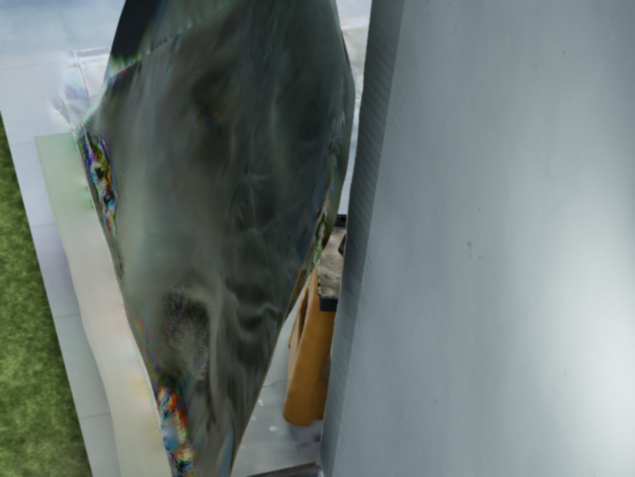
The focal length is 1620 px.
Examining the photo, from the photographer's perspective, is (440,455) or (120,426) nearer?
(440,455)

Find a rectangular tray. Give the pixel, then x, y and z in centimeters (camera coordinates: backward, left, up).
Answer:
(329, 301), at (-441.5, -3.3, -17.3)

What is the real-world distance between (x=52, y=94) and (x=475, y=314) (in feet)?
9.29

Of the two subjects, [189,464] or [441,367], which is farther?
[189,464]

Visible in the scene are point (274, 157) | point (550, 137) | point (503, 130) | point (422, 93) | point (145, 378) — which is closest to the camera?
point (550, 137)

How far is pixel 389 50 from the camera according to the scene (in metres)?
3.47

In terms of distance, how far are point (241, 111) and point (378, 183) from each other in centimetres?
77.3

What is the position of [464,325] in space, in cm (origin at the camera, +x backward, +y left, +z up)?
(-330.0, -30.0, -17.6)

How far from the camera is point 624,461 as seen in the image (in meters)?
2.66

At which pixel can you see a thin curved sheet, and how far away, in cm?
[246,127], 431.1 cm

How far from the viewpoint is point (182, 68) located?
466.2cm

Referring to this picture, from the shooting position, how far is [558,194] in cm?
275.2

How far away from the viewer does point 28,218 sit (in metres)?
5.25

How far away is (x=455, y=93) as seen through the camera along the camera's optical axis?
3.15 metres

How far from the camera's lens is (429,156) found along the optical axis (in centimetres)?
334.5

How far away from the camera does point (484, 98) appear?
300.5 cm

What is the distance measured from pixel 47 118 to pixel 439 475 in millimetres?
2517

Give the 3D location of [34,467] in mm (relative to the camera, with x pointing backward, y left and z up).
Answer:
(-4673, 819, -661)

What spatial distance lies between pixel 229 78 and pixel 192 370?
2.761ft
